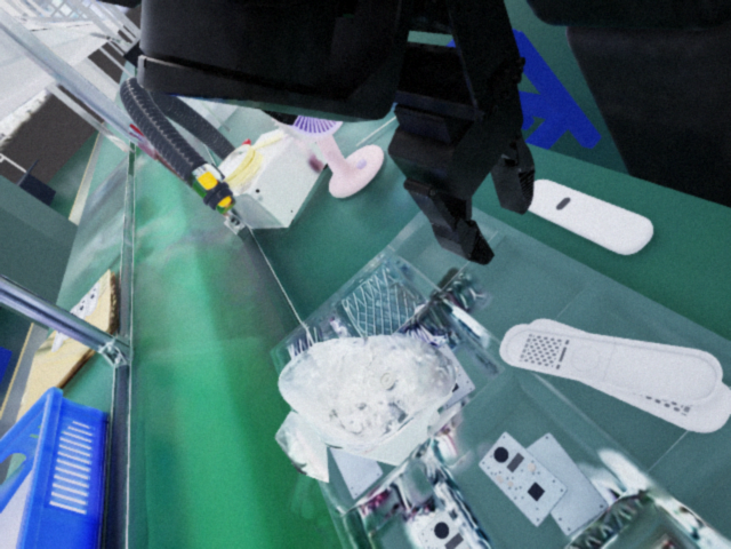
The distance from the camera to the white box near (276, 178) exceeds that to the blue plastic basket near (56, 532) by 23.2 cm.
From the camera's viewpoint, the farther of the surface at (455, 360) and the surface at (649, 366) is the surface at (455, 360).
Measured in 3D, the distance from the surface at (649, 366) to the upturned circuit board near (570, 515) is 11.3 cm.
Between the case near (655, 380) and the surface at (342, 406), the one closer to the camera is the case near (655, 380).
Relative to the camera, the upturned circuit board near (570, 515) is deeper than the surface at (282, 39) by 15.1 cm.
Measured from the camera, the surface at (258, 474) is 60.4 cm away.
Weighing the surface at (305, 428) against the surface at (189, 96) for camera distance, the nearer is the surface at (189, 96).
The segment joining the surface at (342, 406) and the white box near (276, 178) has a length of 50.3 cm.
